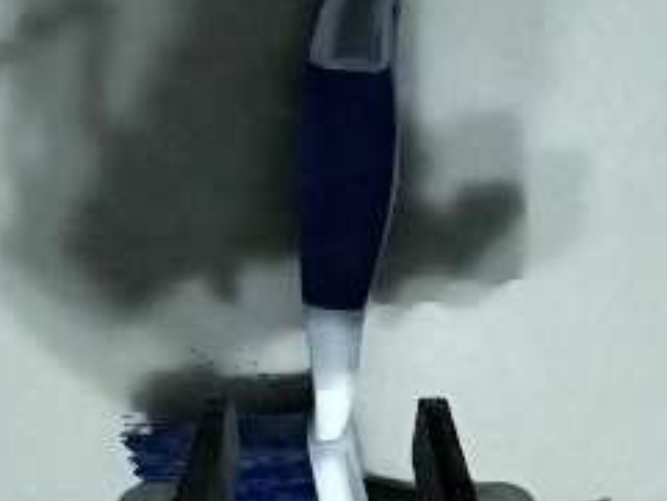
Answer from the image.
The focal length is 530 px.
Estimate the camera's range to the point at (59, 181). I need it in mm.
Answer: Roughly 154 mm.
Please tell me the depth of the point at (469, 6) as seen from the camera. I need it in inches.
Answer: Maybe 5.3 in.
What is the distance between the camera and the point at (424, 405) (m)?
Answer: Roughly 0.118 m from the viewpoint.
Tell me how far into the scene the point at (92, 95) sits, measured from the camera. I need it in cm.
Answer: Maybe 14.4 cm.
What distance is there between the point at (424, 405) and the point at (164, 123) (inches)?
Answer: About 4.1 in.
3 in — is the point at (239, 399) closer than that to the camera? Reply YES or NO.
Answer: NO.
